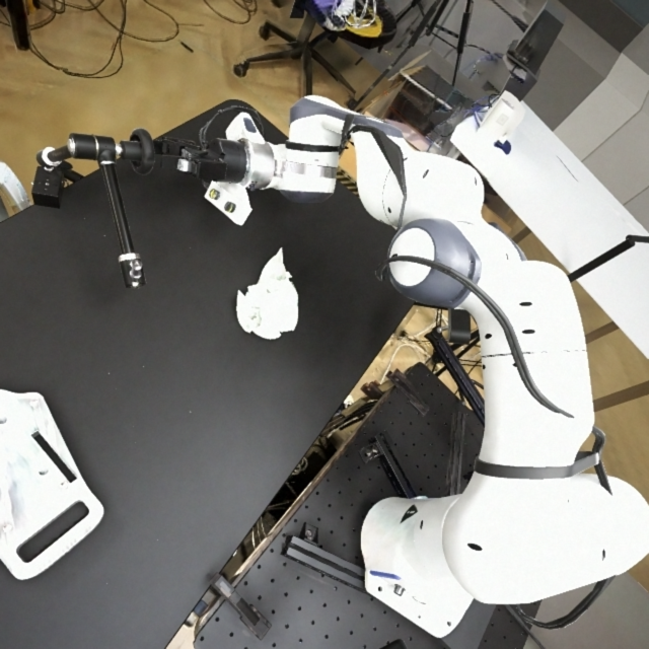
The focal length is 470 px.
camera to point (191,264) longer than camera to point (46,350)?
Yes.
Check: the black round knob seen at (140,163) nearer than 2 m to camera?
Yes.
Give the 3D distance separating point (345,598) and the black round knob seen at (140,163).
0.797 m.
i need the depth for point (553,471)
0.458 m.
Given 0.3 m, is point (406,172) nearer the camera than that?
No.
